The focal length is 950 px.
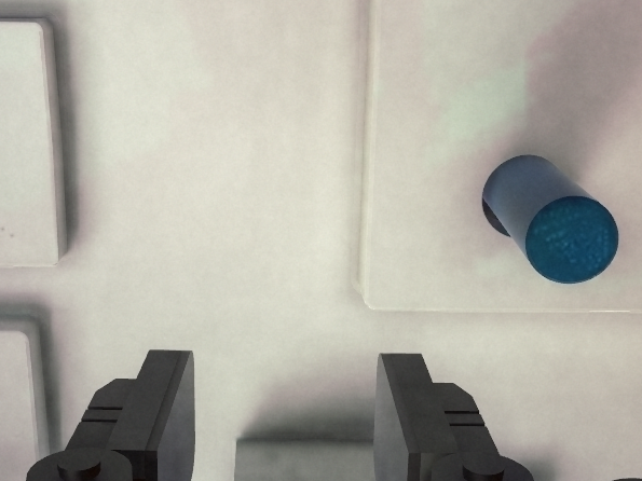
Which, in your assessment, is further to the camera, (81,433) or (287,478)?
(287,478)

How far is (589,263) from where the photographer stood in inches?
6.33

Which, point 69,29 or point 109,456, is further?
point 69,29

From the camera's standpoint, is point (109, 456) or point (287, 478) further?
point (287, 478)

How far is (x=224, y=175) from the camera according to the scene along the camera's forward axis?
0.205 m

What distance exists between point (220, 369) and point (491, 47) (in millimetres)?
93

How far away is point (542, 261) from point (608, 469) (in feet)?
0.294

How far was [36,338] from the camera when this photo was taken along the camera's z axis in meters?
0.210

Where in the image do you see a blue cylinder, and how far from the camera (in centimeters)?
(588, 231), 15.9 centimeters

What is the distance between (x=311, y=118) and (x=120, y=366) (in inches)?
2.82

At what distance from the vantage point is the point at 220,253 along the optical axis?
209 mm

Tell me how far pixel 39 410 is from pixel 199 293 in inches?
1.74

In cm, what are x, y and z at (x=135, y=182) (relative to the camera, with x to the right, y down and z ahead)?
(-4.0, -1.2, 20.5)

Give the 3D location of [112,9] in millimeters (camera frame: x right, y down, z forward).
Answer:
(-43, -47, 194)

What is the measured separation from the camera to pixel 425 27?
18.3 cm

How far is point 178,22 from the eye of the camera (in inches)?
7.69

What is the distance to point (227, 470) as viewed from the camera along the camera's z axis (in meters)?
0.224

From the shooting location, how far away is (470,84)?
0.613ft
